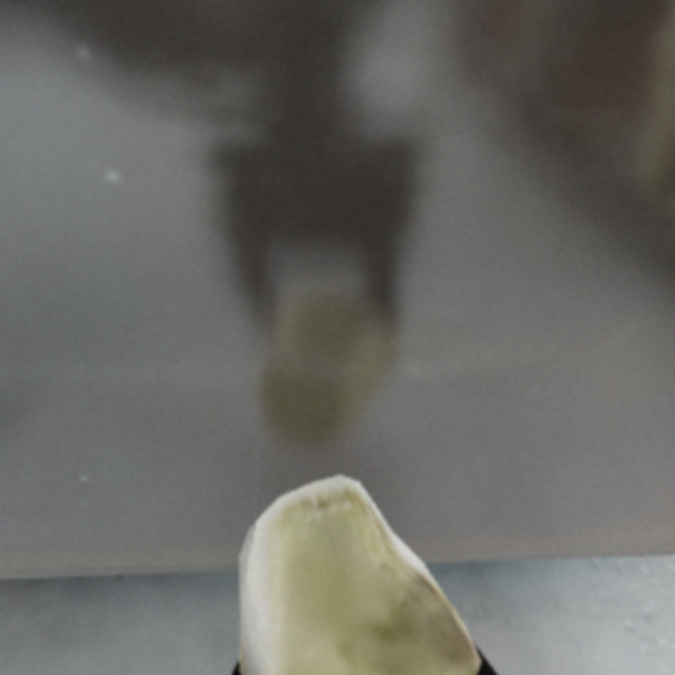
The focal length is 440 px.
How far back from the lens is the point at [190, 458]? 5.1 in
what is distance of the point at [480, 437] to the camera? 5.2 in
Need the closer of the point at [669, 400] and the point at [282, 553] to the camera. the point at [282, 553]
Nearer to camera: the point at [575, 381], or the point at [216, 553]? the point at [575, 381]
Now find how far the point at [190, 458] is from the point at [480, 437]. 3.3 in
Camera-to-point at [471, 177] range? 3.0 in
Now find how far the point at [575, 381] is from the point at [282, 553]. 3.2 in
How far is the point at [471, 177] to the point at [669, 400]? 3.7 in
